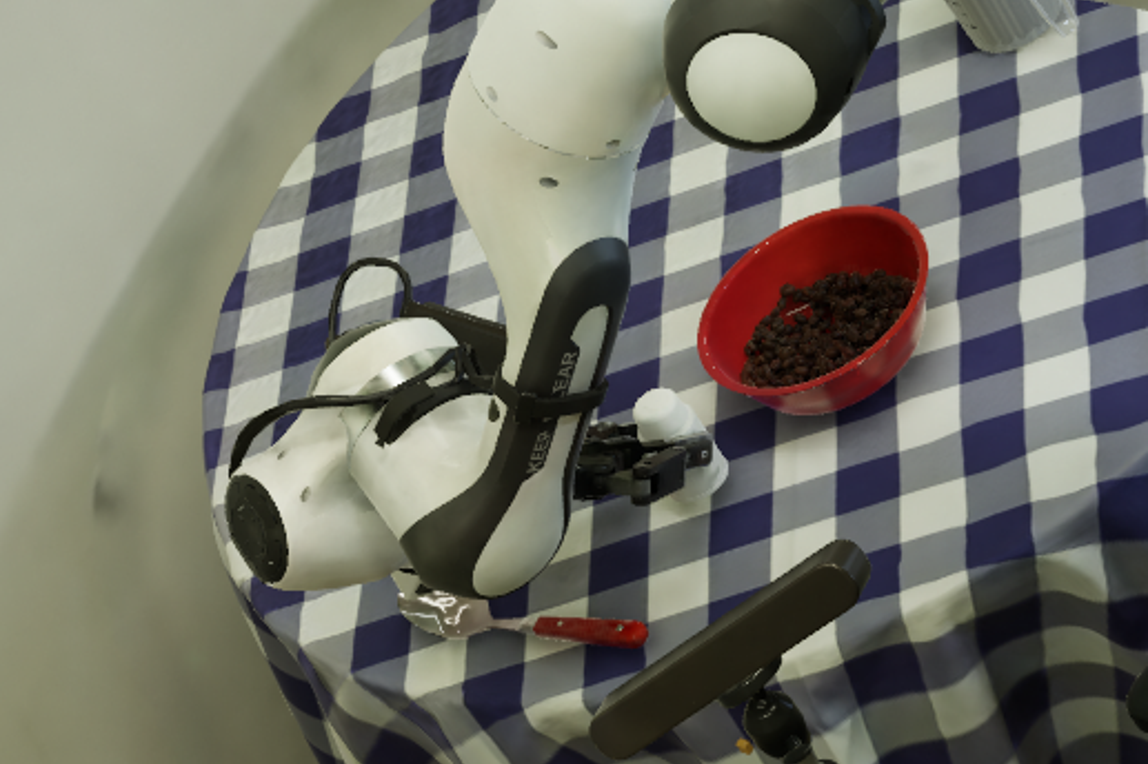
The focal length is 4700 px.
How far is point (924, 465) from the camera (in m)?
2.937
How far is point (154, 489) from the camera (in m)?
3.600
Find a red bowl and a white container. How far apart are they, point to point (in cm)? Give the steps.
Red bowl: pixel (831, 247), depth: about 307.2 cm
White container: pixel (658, 423), depth: about 296.9 cm
Difference across the image: about 16.5 cm
Depth difference = 307.2 - 296.9 = 10.3 cm
Distance = sqrt(difference across the image^2 + depth difference^2) = sqrt(16.5^2 + 10.3^2) = 19.5 cm
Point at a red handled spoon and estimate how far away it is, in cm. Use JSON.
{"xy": [447, 616], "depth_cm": 305.5}
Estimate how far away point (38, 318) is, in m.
3.499
